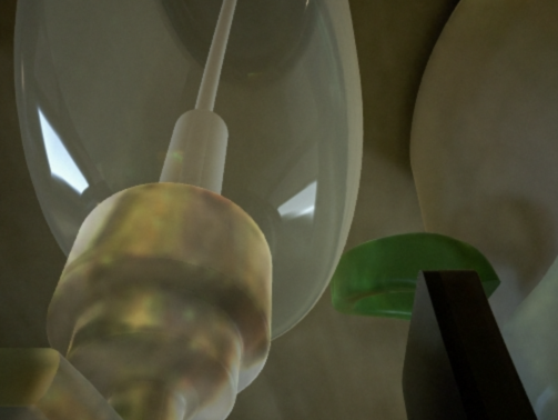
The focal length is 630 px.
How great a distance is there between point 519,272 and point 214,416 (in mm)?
94

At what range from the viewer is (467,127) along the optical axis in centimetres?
20.8

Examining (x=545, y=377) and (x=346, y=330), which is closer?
(x=545, y=377)

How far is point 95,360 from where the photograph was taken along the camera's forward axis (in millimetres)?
70

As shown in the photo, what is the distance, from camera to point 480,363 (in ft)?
0.20

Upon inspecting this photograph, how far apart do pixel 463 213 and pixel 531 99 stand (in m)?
0.04

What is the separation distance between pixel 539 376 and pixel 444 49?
0.630ft

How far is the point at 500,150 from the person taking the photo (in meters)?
0.17

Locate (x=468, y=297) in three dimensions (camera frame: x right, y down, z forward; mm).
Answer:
(21, 10, 69)

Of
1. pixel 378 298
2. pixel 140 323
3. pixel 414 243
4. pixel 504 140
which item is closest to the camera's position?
pixel 140 323

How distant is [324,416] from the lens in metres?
0.44

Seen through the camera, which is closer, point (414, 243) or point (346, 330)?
point (414, 243)

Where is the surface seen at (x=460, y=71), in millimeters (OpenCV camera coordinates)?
(67, -51, 233)

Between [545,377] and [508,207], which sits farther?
[508,207]

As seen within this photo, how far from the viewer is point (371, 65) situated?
295 mm

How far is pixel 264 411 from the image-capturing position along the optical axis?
0.43 m

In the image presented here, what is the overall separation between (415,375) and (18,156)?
291 millimetres

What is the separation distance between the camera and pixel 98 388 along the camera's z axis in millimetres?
72

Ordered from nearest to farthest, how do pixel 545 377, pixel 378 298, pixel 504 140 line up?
pixel 545 377 < pixel 504 140 < pixel 378 298

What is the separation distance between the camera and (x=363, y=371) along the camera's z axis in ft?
1.36

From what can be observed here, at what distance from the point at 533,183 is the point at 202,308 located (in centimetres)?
10.4

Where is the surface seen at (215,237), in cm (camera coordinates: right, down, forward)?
(-0.8, 0.3, 7.9)

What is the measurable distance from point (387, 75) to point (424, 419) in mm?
246
